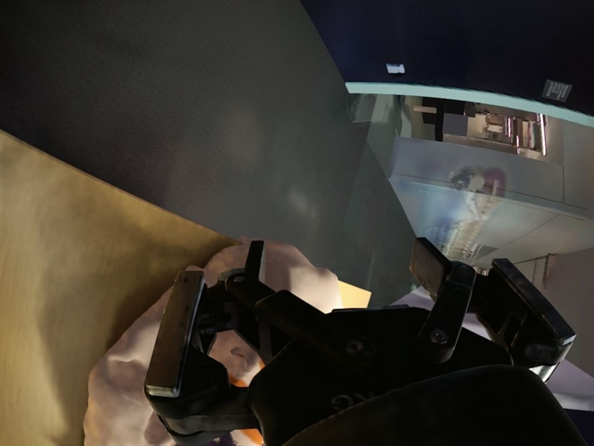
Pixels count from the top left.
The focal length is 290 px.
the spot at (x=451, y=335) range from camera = 72 mm.
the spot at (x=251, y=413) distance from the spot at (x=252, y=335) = 48 mm.
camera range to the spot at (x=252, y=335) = 112 mm.
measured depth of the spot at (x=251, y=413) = 64 mm.
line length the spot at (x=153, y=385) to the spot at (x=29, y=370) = 86 mm.
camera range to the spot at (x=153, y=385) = 56 mm.
